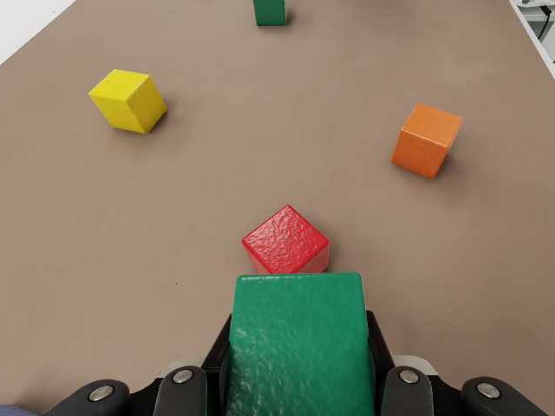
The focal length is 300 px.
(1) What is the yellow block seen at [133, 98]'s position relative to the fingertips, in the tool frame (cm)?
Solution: Left by 19.2cm, up by 14.5cm, forward by 22.1cm
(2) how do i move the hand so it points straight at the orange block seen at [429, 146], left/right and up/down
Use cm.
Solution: Right by 11.6cm, up by 9.0cm
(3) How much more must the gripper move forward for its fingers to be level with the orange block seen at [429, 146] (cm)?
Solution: 17.1cm
